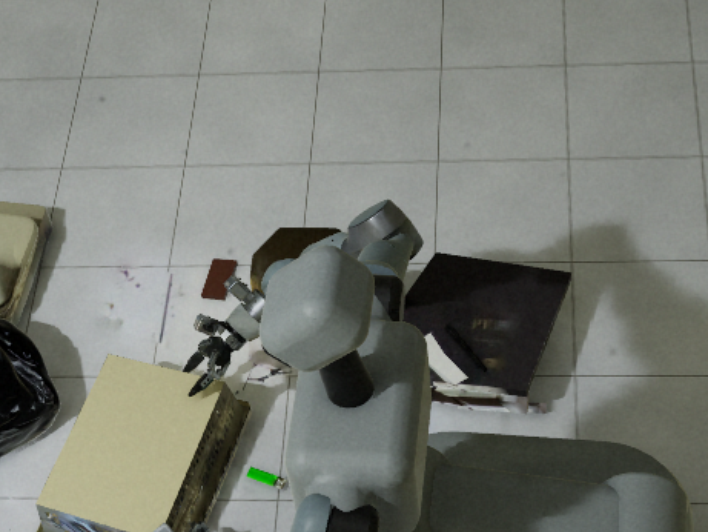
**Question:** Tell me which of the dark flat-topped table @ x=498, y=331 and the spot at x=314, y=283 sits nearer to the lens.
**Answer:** the spot at x=314, y=283

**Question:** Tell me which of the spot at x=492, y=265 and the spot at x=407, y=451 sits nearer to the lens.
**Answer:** the spot at x=407, y=451

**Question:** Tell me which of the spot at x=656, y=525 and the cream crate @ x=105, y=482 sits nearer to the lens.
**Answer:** the spot at x=656, y=525

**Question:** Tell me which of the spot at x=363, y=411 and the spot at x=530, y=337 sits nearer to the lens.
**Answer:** the spot at x=363, y=411

